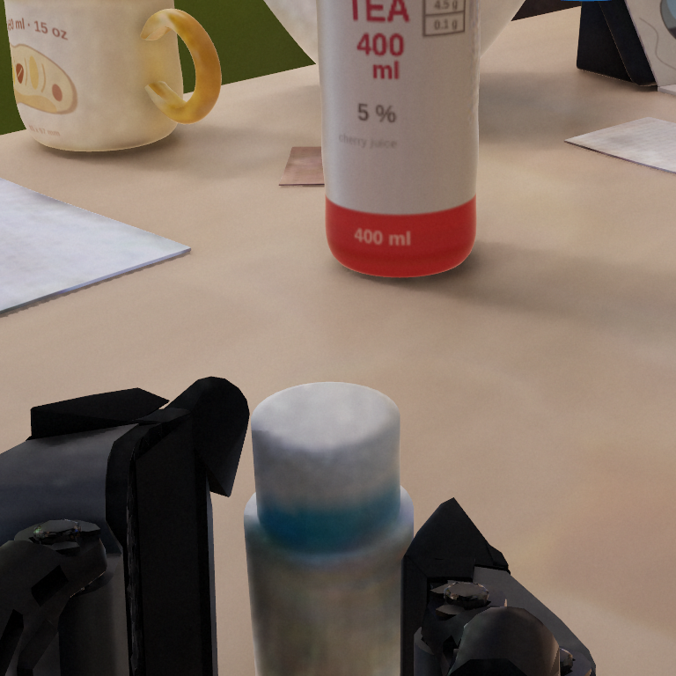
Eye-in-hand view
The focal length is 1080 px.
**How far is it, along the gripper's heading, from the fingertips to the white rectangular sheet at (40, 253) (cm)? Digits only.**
28.5

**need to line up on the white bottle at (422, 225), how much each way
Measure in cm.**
1.2 to the right / 2.6 up

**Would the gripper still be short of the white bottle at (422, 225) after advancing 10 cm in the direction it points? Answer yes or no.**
yes

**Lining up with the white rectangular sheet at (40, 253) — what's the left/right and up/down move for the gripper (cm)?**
14.8 to the left / 1.1 up

